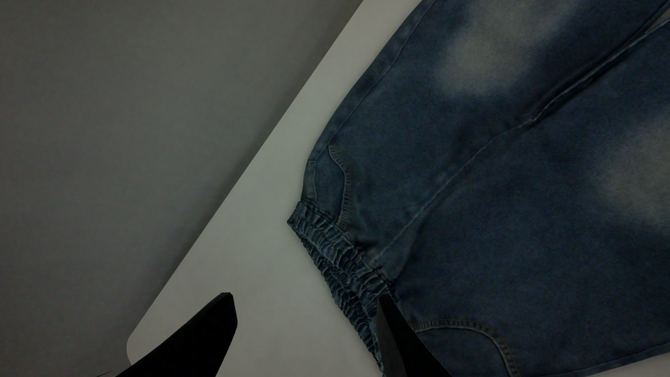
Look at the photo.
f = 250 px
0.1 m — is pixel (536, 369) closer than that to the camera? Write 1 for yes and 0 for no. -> 0
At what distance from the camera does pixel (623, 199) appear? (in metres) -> 0.209 m
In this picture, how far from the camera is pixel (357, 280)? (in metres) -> 0.283 m
